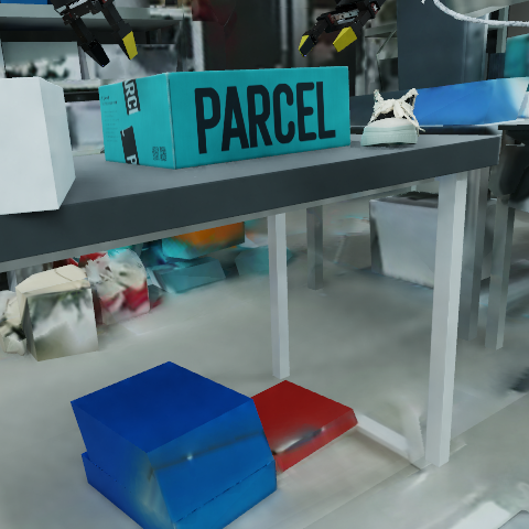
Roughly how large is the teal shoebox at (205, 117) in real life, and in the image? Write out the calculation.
True span ≈ 48.6 cm
Edge pixels: (102, 126), (349, 106)
Apparent span = √((349 - 102)² + (126 - 106)²) = 248 px
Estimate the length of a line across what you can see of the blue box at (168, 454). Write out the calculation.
True span ≈ 44.2 cm
Edge pixels: (89, 483), (261, 421)
Apparent span = √((261 - 89)² + (483 - 421)²) = 183 px
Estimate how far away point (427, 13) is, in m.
2.367
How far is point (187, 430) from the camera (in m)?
1.173
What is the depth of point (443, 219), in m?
1.173
